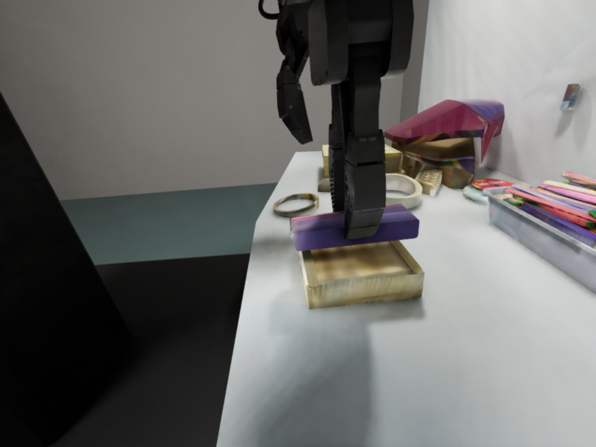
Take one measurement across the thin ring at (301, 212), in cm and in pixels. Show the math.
Real size: about 7.9 cm
Edge pixels: (273, 208), (318, 202)
Apparent size = sqrt((318 - 273)^2 + (208 - 202)^2) = 45 px
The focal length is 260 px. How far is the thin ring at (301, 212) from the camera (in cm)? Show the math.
Distance from the camera = focal length * real size / apparent size = 260 * 7.9 / 45 = 45.6 cm
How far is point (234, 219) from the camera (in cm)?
154.1
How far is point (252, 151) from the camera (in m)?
1.988
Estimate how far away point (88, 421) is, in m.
0.298
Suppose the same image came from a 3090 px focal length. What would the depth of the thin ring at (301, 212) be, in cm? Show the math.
Distance from the camera = focal length * real size / apparent size = 3090 * 7.9 / 45 = 542.5 cm
